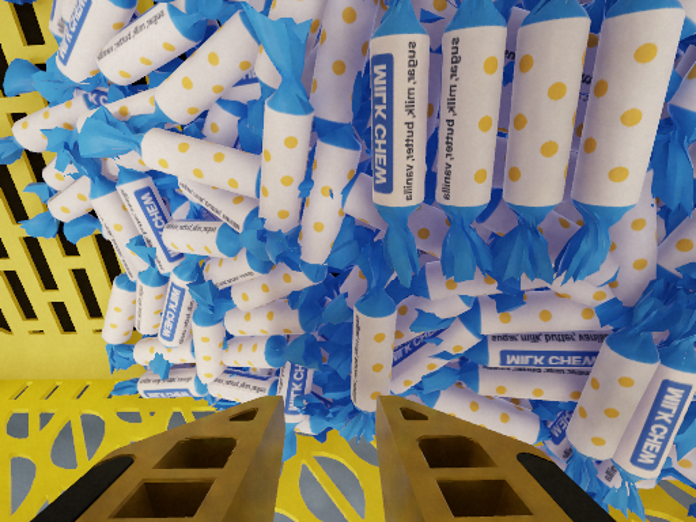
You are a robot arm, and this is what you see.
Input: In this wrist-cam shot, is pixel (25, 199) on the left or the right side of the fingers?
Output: Left.
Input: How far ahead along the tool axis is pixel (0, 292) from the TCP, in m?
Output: ~0.090 metres.
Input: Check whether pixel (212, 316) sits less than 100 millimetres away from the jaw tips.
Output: Yes.
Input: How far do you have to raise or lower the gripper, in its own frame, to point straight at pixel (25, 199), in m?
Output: Up by 0.032 metres.
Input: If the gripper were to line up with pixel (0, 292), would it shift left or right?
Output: Left.
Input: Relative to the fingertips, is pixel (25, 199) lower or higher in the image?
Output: Higher.
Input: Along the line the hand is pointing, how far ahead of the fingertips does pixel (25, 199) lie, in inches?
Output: ~3.5 inches.
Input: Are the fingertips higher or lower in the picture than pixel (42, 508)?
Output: Higher.
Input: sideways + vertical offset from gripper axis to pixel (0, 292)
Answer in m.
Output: Left by 0.158 metres; down by 0.014 metres.
